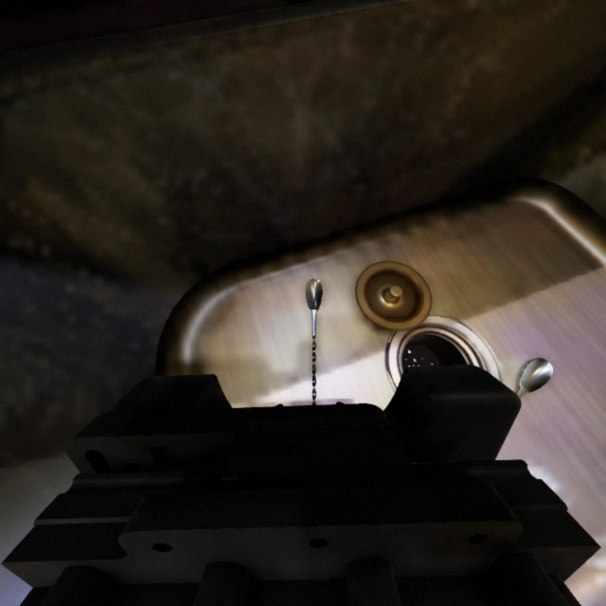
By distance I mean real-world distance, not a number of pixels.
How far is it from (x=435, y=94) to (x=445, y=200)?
142 mm

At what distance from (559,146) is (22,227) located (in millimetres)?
469

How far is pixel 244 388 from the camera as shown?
0.187 m

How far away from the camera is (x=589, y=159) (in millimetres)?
216

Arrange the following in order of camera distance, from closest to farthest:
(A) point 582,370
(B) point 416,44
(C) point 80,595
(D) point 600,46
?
(C) point 80,595 < (B) point 416,44 < (D) point 600,46 < (A) point 582,370

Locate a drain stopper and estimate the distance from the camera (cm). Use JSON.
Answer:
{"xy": [390, 292], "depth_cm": 20.0}

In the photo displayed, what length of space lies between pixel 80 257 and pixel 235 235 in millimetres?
103

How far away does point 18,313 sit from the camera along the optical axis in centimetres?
9.6

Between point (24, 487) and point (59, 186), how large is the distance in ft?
0.463

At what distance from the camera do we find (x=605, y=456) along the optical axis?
0.162m

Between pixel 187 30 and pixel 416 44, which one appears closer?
pixel 187 30

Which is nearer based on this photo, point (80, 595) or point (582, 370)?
point (80, 595)

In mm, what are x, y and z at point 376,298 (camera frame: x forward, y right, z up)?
(213, 82, 5)

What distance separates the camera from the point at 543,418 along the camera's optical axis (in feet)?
0.570

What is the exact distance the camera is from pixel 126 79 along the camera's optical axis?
0.085 meters

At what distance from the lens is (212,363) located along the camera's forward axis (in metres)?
0.195

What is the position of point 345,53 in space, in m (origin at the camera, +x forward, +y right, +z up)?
(0.101, 0.022, 0.133)

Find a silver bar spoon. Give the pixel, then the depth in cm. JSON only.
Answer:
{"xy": [314, 294], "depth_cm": 21.9}

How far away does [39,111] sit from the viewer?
81 millimetres
